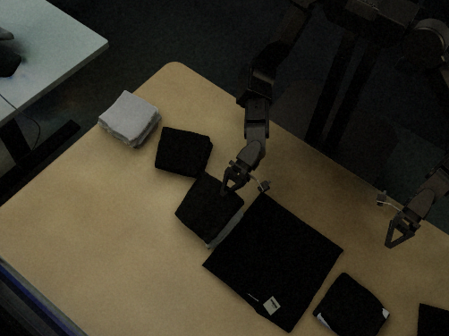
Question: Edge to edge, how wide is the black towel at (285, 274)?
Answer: Something like 1.0 feet.

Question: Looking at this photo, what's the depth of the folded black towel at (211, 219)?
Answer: Close to 4.8 feet.

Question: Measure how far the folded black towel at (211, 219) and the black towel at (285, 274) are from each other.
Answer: About 0.9 feet.

